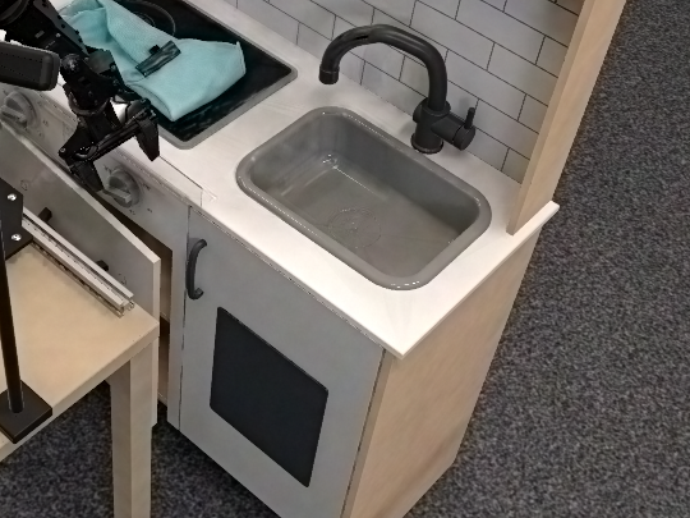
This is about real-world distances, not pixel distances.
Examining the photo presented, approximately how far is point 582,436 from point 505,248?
60.1 cm

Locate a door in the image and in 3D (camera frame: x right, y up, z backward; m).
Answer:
(279,365), at (-0.071, -0.114, -1.250)

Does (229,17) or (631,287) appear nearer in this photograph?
(229,17)

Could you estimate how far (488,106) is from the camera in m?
1.24

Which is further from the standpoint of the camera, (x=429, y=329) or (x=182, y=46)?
(x=182, y=46)

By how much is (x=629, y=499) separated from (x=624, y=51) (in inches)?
40.52

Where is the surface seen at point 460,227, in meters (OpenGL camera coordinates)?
(0.125, 0.035, -1.268)

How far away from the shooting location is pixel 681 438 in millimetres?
1733

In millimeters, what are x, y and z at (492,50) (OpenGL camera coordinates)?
(151, 214, -1190)

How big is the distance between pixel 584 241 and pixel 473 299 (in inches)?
31.29

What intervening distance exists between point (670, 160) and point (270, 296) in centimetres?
117.8

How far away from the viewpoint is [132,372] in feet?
3.65

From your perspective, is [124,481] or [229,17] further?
[229,17]

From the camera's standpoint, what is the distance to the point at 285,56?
4.469 feet

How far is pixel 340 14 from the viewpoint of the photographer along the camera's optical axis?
1303 millimetres

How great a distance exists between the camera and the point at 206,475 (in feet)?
5.19

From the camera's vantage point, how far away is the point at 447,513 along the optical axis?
1596mm

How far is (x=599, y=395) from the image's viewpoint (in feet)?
5.79
